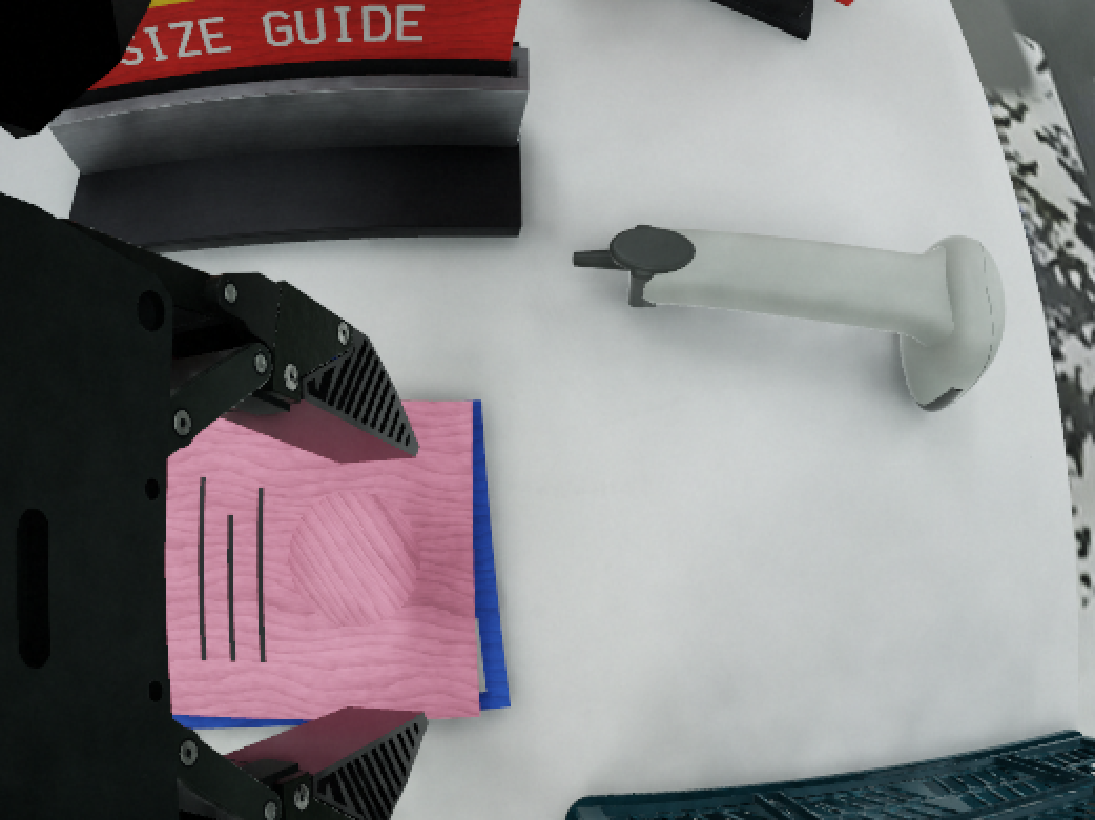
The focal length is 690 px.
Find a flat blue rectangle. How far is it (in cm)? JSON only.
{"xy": [488, 669], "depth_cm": 24.5}
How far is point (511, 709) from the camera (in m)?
0.250
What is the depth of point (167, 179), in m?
0.226
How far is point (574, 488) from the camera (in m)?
0.270
